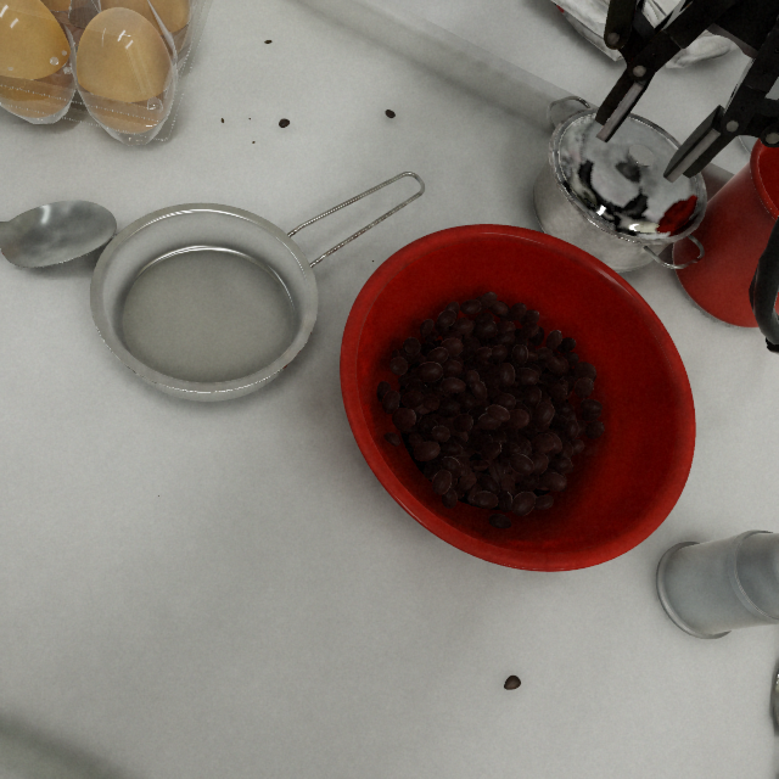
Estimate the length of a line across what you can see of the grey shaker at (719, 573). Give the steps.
Physical size ≈ 4.2 cm
Endpoints: (713, 540), (730, 632)
Apparent size = sqrt((730 - 713)^2 + (632 - 540)^2) = 94 px
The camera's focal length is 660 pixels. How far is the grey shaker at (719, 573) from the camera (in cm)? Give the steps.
Distance from the camera = focal length * physical size / apparent size = 660 * 4.2 / 94 = 29.5 cm
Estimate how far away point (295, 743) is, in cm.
26.2
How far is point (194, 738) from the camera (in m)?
0.255
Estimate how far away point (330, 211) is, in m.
0.331
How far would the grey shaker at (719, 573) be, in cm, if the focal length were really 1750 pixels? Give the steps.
Distance from the camera = focal length * physical size / apparent size = 1750 * 4.2 / 94 = 78.2 cm
